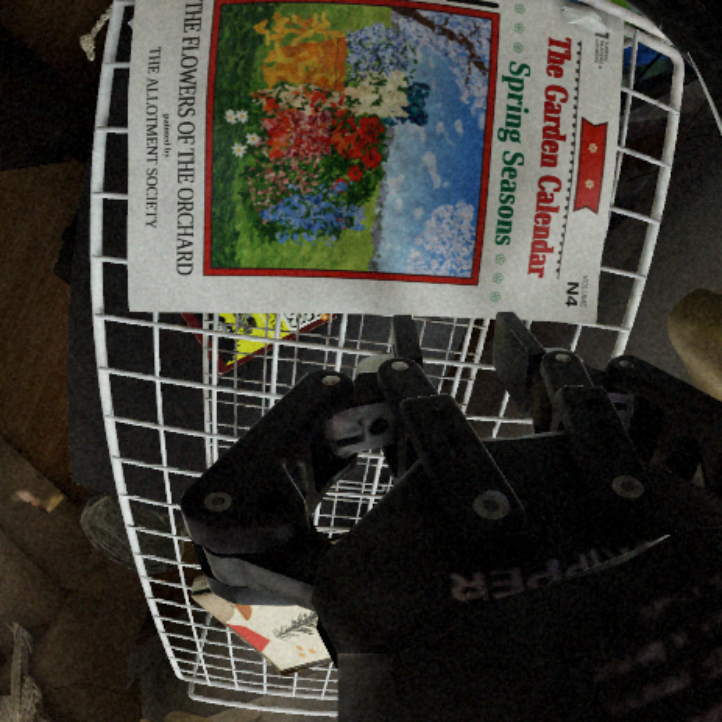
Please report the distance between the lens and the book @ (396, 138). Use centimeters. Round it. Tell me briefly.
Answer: The camera is separated from the book @ (396, 138) by 15 cm.
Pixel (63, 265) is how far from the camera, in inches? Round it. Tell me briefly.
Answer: The range from the camera to pixel (63, 265) is 36 in.
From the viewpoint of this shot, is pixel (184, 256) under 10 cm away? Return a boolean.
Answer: false
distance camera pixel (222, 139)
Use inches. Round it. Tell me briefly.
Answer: Pixel (222, 139) sits 6 in from the camera.
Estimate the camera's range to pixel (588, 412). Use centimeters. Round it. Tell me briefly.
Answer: From where the picture was taken, pixel (588, 412) is about 9 cm away.
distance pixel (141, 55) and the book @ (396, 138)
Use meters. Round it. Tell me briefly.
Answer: Going straight from pixel (141, 55) to the book @ (396, 138) covers 0.10 m.
